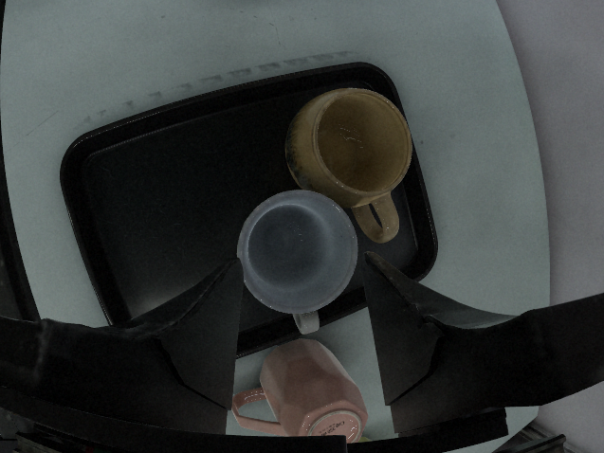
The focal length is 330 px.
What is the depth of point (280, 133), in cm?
31.9
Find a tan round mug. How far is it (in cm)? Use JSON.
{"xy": [366, 126], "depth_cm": 31.6}
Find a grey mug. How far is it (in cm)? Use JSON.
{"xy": [298, 242], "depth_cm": 30.2}
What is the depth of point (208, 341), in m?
0.097
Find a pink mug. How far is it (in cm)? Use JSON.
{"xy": [318, 390], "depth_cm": 24.2}
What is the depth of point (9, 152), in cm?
24.8
